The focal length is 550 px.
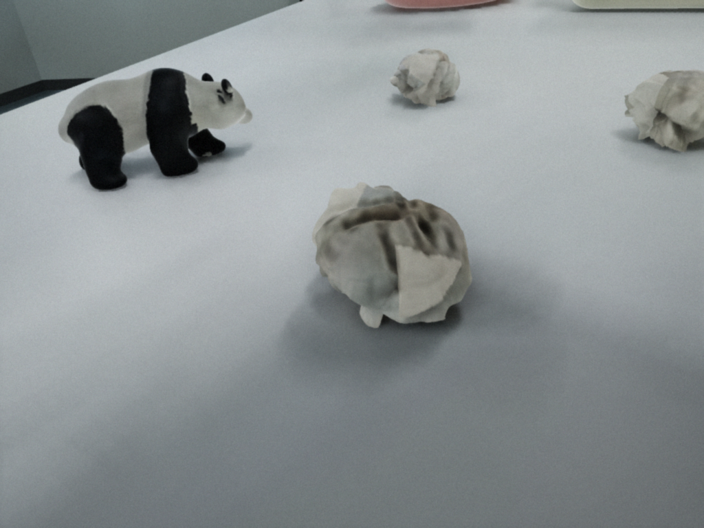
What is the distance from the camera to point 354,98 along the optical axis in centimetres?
35.3

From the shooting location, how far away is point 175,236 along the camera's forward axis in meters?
0.203

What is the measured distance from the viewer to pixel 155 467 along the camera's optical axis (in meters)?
0.113

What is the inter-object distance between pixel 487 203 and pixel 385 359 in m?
0.093

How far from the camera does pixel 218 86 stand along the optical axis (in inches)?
10.04

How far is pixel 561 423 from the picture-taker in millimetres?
113

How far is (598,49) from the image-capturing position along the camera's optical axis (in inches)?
16.27

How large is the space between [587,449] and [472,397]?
0.082 feet

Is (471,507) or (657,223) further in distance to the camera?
(657,223)

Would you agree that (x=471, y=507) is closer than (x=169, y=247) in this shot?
Yes

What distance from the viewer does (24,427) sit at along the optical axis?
0.412ft

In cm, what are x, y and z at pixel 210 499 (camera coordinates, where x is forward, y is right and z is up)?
(10.5, -2.7, -4.5)

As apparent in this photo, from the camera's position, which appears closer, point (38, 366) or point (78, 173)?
point (38, 366)

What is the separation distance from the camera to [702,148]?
0.761ft

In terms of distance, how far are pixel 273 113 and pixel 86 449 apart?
256mm

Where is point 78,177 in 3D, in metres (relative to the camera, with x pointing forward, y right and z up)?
(0.270, -0.133, 0.042)

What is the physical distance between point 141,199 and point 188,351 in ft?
0.384
